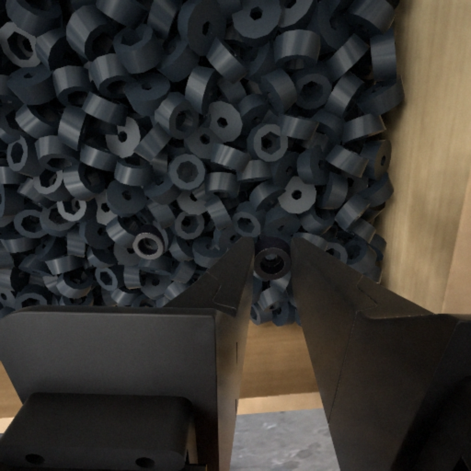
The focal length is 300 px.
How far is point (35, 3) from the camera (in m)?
0.100
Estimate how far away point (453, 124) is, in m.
0.083
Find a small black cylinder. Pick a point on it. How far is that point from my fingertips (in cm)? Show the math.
Where the fingertips would meet: at (267, 250), depth ≈ 11.2 cm
Small black cylinder: at (269, 266), depth ≈ 11.4 cm
Forward = object depth − fingertip depth = 11.4 − 11.2 = 0.2 cm
Right of the fingertips ≈ 0.1 cm
Down from the fingertips ≈ 0.6 cm
Total distance = √(forward² + right² + down²) = √(0.2² + 0.1² + 0.6²) = 0.6 cm
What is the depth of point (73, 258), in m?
0.137
